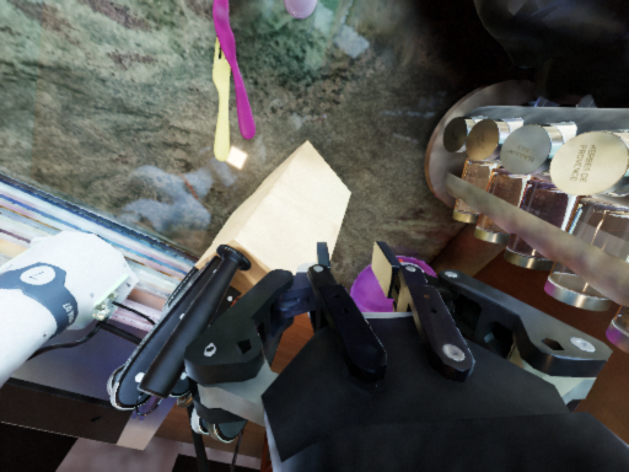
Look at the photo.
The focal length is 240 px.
In camera coordinates, the sharpening steel at column 154, row 384 has a depth of 0.143 m.
Subtracting the depth of the purple plastic utensil at column 229, row 44 from that of the spot at pixel column 428, row 140 gives 0.072 m.
Of the yellow green utensil at column 220, row 65 and the spot at pixel column 425, row 418, nearest the camera position is the spot at pixel column 425, row 418.
The range from the camera to the spot at pixel column 199, row 31 is 0.311 m.
For the spot at pixel column 48, row 306 versus the spot at pixel column 344, row 310, closer to the camera is the spot at pixel column 344, row 310.
